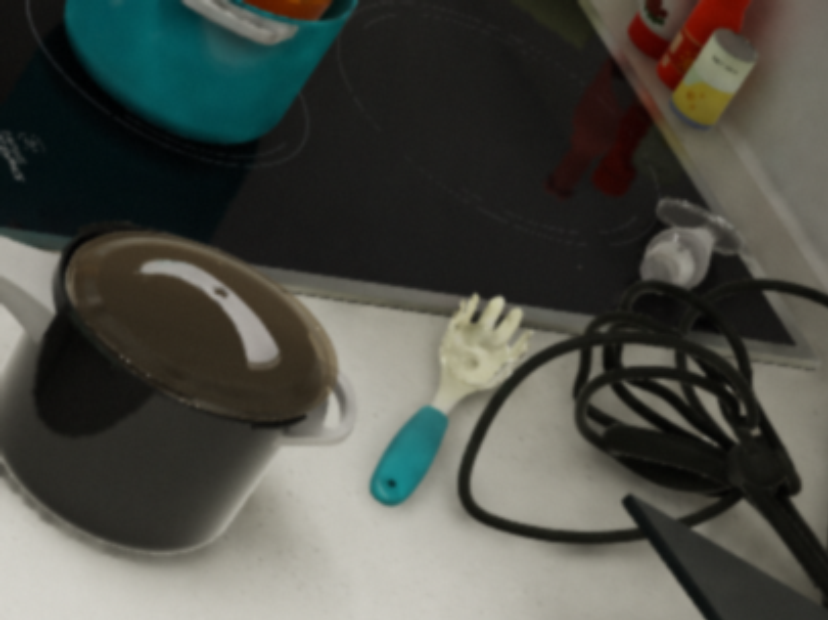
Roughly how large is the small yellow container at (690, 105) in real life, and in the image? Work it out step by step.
Physical size ≈ 5.1 cm
Opposite edges: (684, 122), (742, 36)
Size in pixels = √((742 - 684)² + (122 - 36)²) = 104 px
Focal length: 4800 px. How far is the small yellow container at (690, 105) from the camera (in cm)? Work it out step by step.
Depth = focal length · physical size / size in pixels = 4800 · 5.1 / 104 = 235.4 cm
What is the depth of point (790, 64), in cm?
239.4
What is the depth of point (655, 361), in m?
2.21
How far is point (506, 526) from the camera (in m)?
2.03
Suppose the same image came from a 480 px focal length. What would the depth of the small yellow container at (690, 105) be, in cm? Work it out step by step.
Depth = focal length · physical size / size in pixels = 480 · 5.1 / 104 = 23.5 cm
